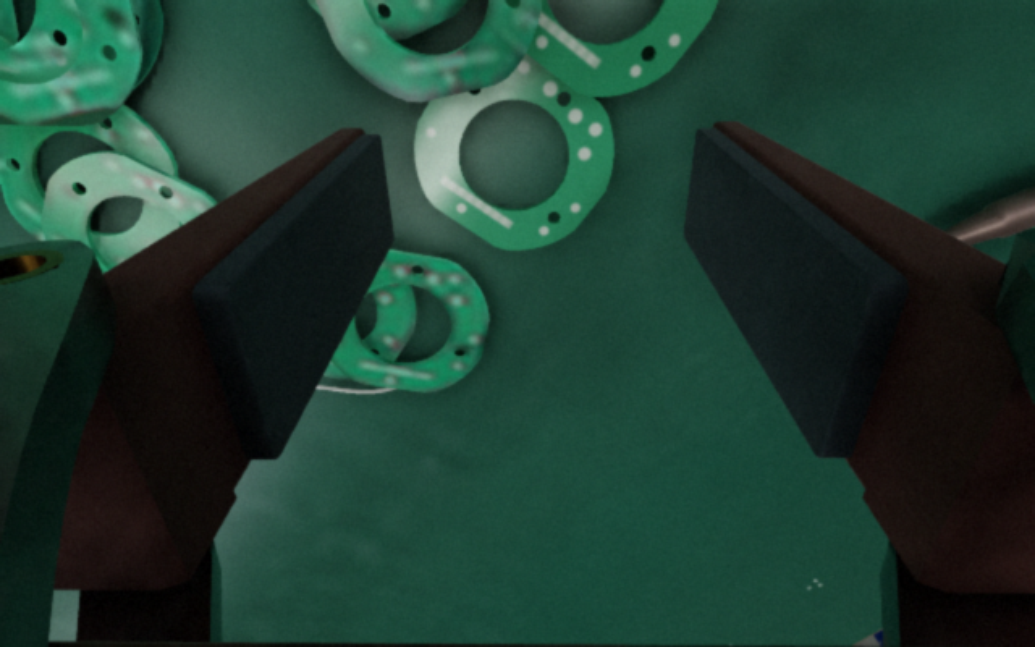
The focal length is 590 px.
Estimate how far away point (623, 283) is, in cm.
14.9
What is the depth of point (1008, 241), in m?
0.141
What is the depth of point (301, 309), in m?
0.065
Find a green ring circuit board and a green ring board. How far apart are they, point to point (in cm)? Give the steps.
Green ring circuit board: pixel (443, 151), depth: about 13.1 cm
Green ring board: pixel (63, 201), depth: about 13.5 cm
Offset in the image plane: about 8.8 cm
Depth offset = 13.5 - 13.1 = 0.4 cm
Total distance = sqrt(offset in the image plane^2 + depth offset^2) = sqrt(8.8^2 + 0.4^2) = 8.8 cm
